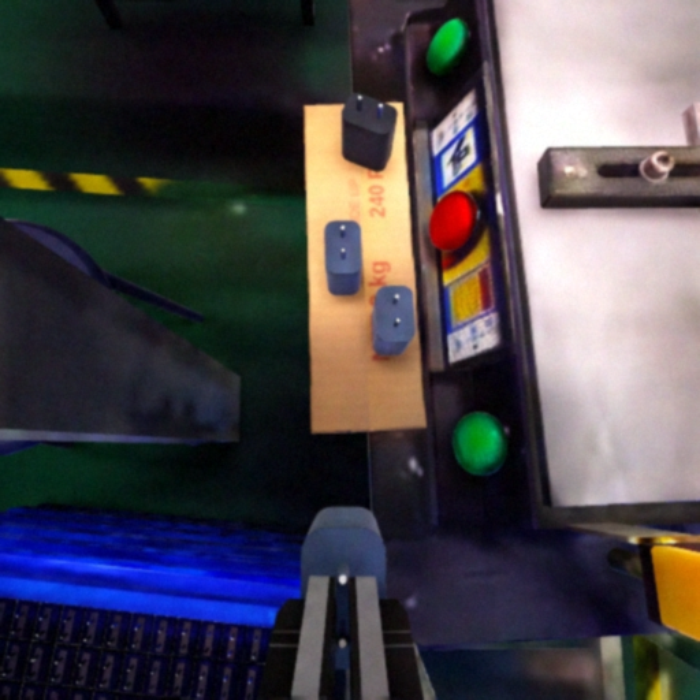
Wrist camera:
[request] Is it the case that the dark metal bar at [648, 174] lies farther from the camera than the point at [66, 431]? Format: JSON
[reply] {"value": false}
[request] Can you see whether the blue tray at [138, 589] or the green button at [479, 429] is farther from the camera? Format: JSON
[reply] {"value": "blue tray"}
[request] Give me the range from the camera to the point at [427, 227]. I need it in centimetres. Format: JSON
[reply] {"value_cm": 35.8}
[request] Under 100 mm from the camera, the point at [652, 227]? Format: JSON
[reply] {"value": false}
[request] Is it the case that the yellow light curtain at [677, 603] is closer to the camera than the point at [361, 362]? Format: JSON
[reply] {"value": true}
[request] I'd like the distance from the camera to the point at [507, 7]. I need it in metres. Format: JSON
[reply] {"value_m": 0.317}
